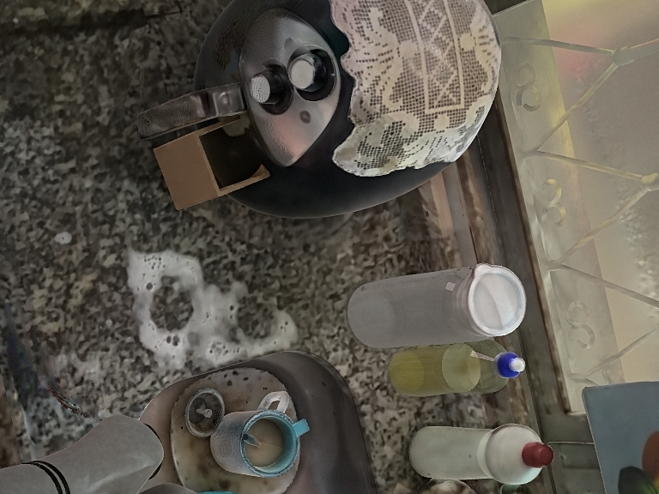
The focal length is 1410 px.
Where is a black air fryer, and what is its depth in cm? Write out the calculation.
Location: (275, 128)
Opposite edges: (204, 40), (335, 215)
Apparent size = sqrt((335 - 204)^2 + (215 - 40)^2) = 219 px
Real size: about 25.3 cm
Distance from the camera = focal length * real size / apparent size = 1410 * 25.3 / 219 = 162.9 cm
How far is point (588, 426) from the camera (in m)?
1.650
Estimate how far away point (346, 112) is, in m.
1.463
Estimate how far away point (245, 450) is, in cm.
178.2
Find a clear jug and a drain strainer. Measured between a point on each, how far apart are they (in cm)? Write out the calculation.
Clear jug: at (426, 308), depth: about 161.4 cm
Drain strainer: at (202, 424), depth: about 182.0 cm
Gap in the image plane: about 31.8 cm
Depth gap = 182.0 - 161.4 = 20.6 cm
Distance = sqrt(gap in the image plane^2 + depth gap^2) = sqrt(31.8^2 + 20.6^2) = 37.9 cm
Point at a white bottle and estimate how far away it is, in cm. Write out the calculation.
Location: (457, 449)
Opposite edges: (475, 428), (475, 479)
Apparent size = 479 - 428 = 51 px
Real size: about 6.1 cm
Distance from the camera = focal length * real size / apparent size = 1410 * 6.1 / 51 = 168.6 cm
